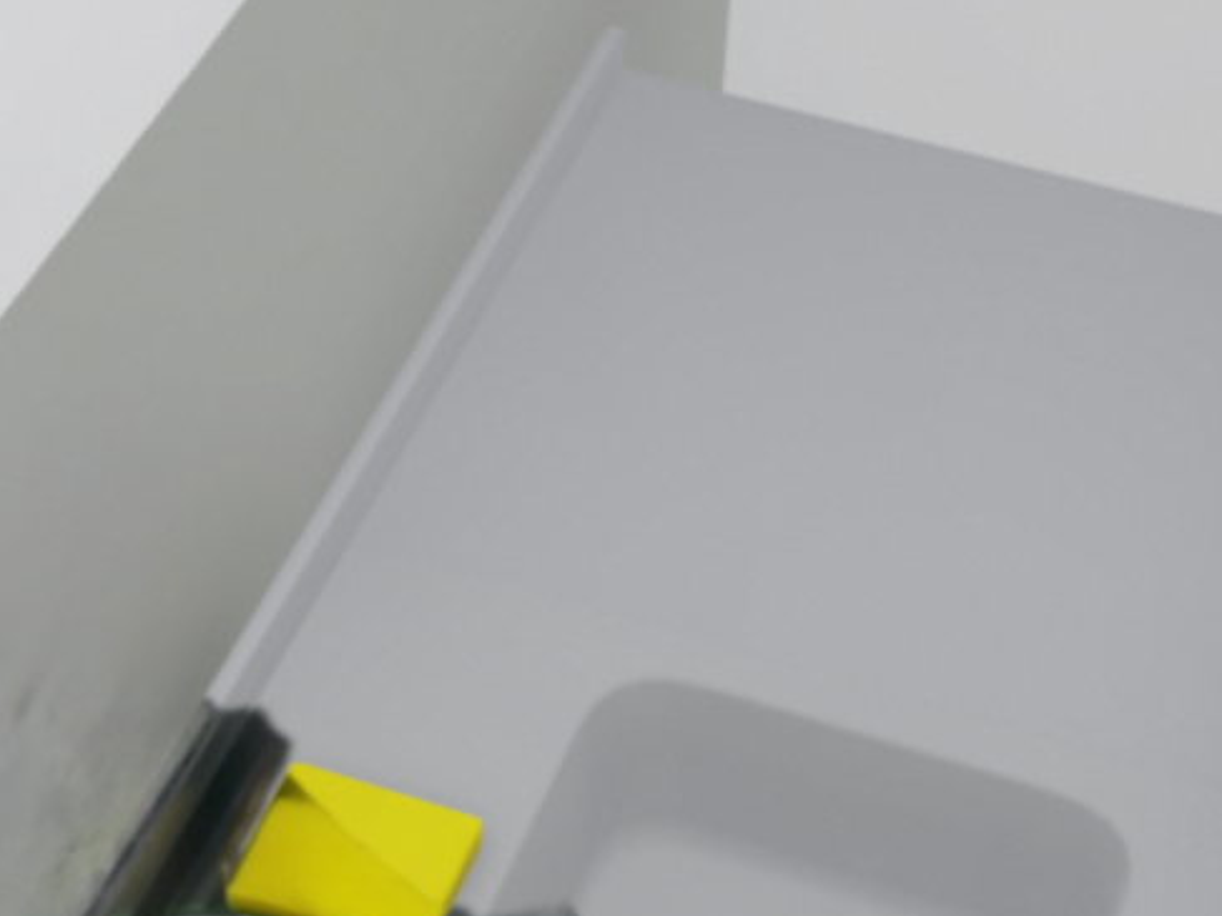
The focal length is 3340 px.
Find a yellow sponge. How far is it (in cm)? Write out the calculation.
Pixel: (327, 869)
Endpoints: (253, 833), (456, 896)
Size in the image = sqrt((456 - 253)**2 + (896 - 833)**2) = 213 px
Physical size ~ 11.0 cm
Depth = focal length * physical size / size in the image = 3340 * 11.0 / 213 = 172.5 cm
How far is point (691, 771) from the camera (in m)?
1.88
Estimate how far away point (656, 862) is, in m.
1.91
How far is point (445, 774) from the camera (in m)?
1.78
